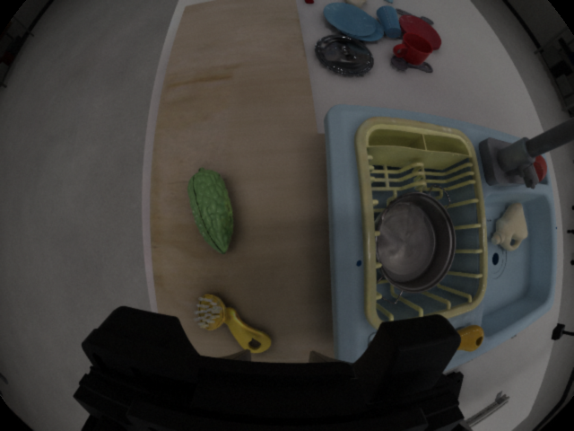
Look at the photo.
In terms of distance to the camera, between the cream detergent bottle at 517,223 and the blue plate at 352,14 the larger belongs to the blue plate.
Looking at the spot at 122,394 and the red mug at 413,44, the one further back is the red mug at 413,44.
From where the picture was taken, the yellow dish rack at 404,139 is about 20 centimetres away.
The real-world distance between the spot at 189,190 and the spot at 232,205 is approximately 5 centimetres.
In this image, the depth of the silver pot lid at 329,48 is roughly 30 centimetres.
